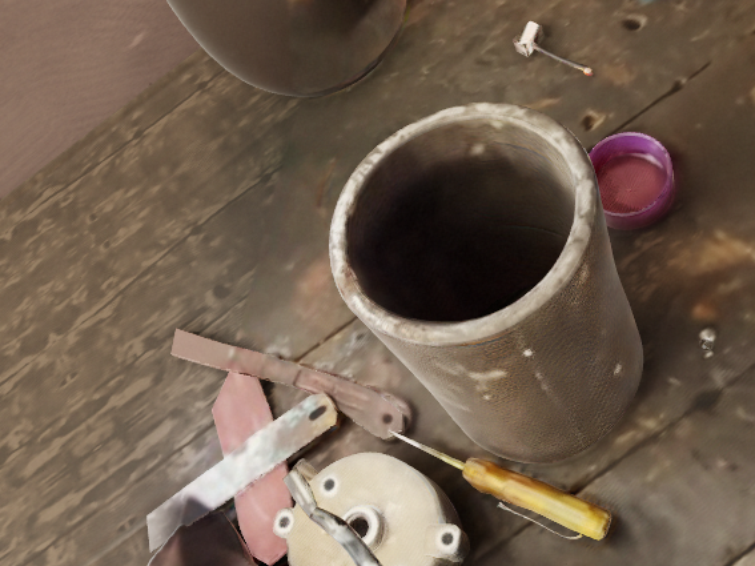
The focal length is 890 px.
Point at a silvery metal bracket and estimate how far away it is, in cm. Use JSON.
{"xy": [301, 417], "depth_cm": 50.9}
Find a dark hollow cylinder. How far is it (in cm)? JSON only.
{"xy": [538, 366], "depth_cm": 35.8}
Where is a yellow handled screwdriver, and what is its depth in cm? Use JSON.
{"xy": [518, 490], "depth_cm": 44.5}
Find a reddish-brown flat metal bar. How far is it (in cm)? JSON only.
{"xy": [249, 364], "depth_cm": 54.3}
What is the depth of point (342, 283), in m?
0.356
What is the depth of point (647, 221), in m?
0.495
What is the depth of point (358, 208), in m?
0.377
